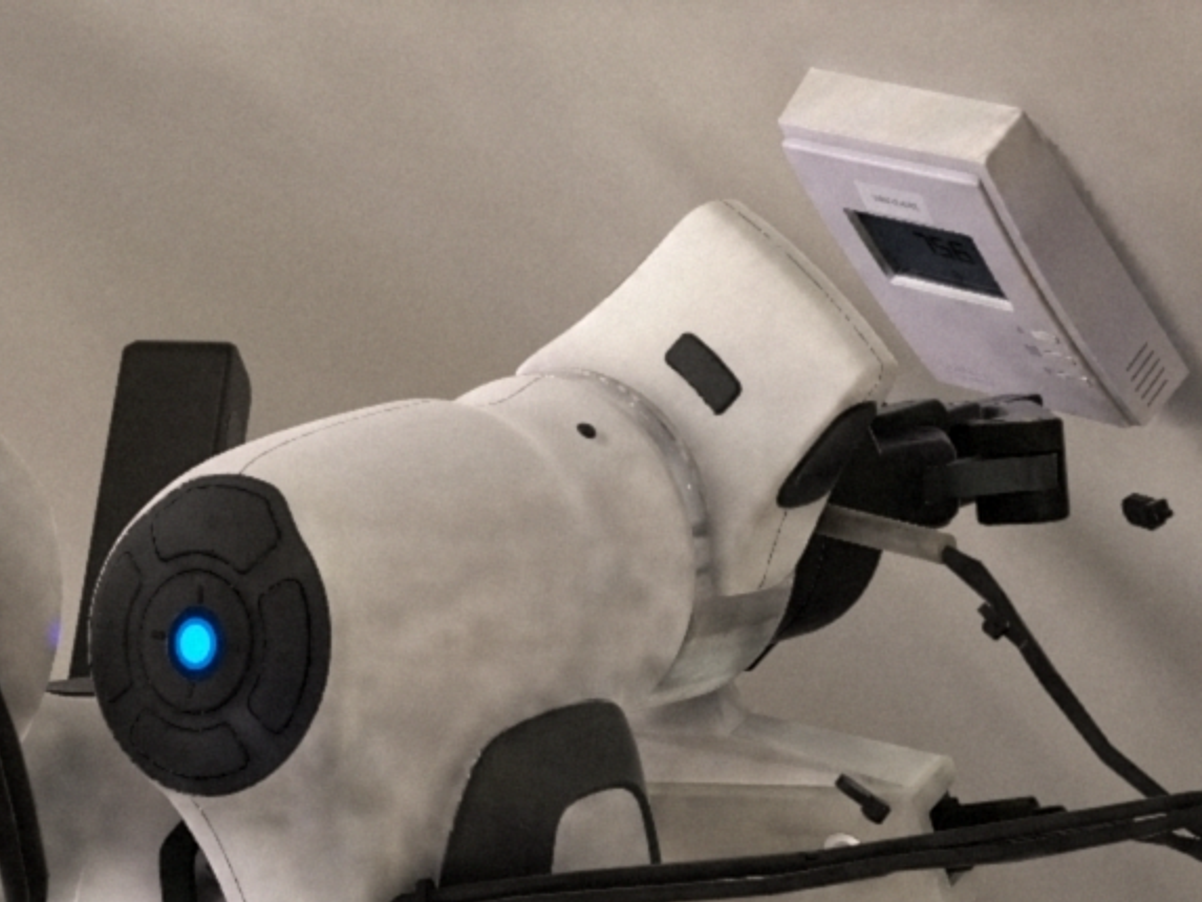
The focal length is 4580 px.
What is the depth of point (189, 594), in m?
1.012
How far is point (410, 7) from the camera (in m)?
1.430
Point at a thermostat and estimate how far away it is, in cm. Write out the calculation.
Position in the image: (974, 208)
Endpoints: (869, 79), (1084, 417)
Apparent size = sqrt((1084 - 869)^2 + (417 - 79)^2) = 401 px
True size: about 12.0 cm
Depth = focal length * true size / apparent size = 4580 * 12.0 / 401 = 137.1 cm
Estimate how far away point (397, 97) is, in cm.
149.8
